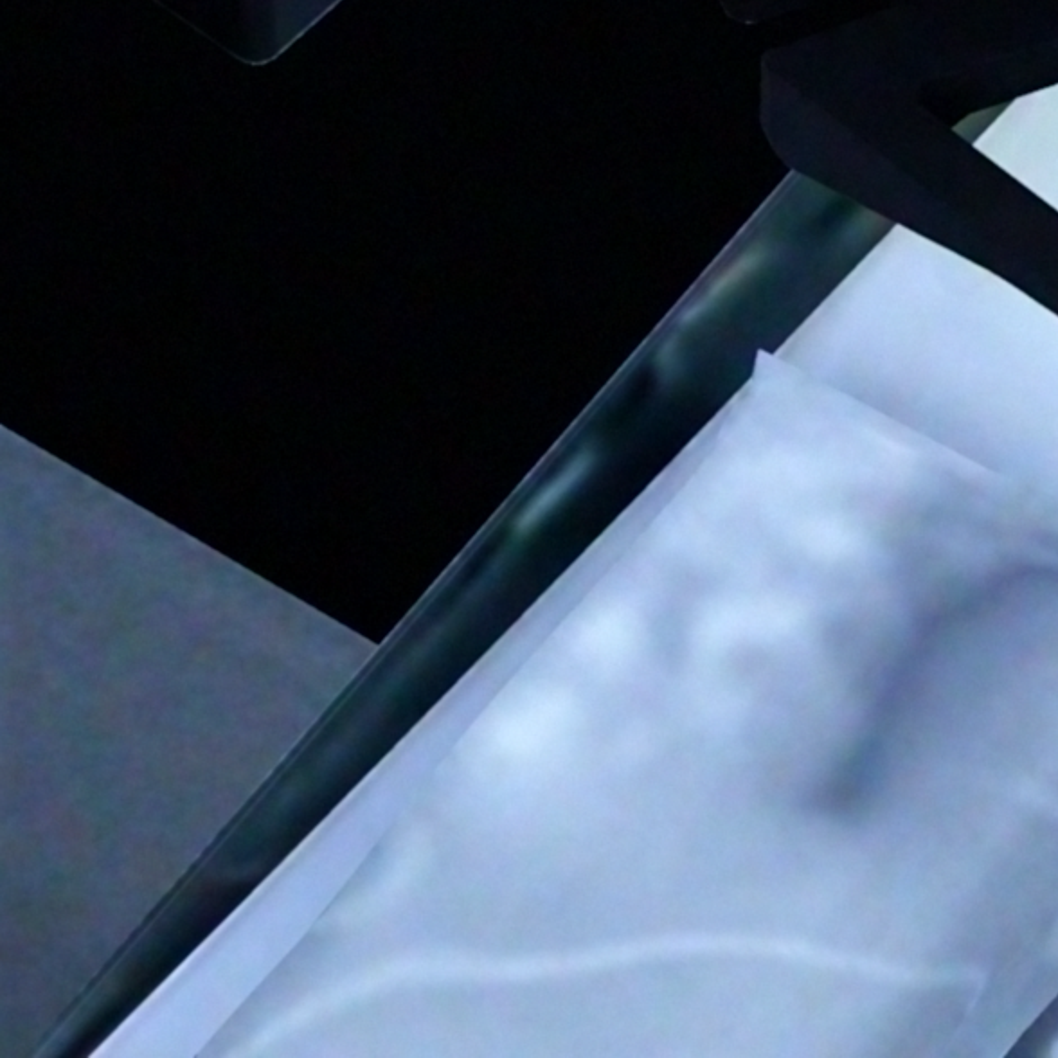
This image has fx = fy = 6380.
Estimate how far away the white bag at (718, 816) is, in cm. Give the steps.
True size ≈ 9.3 cm
Edges: (525, 662), (1009, 1049)
Size in pixels = √((1009 - 525)² + (1049 - 662)²) = 620 px
Distance = focal length × true size / size in pixels = 6380 × 9.3 / 620 = 95.7 cm
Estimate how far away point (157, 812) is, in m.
1.66
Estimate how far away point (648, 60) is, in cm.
206.6
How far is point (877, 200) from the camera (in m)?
0.84
